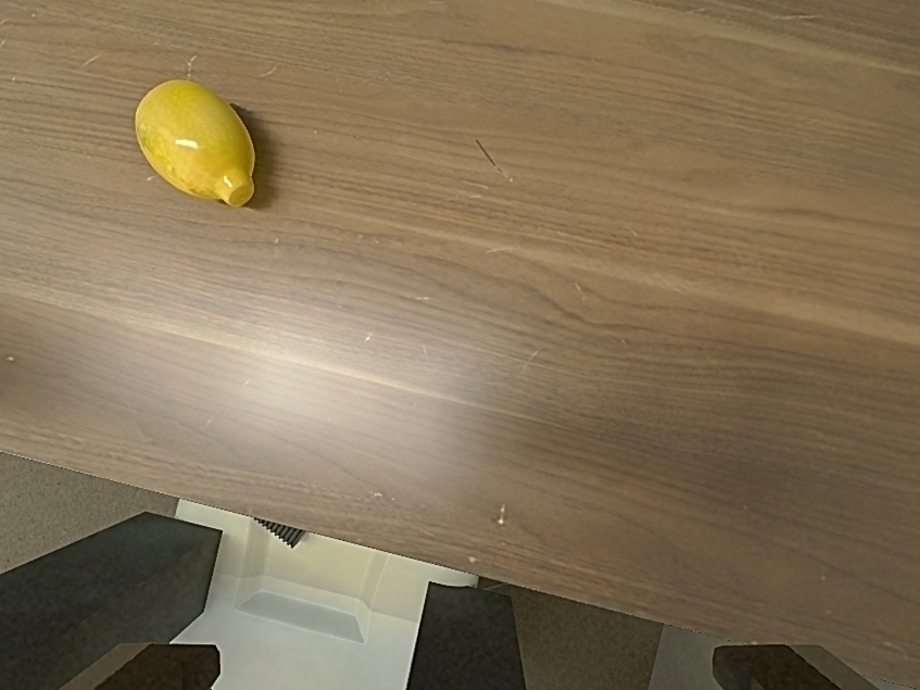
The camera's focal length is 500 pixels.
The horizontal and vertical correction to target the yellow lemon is 155 millimeters to the left and 185 millimeters up.
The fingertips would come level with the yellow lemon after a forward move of 202 millimeters.
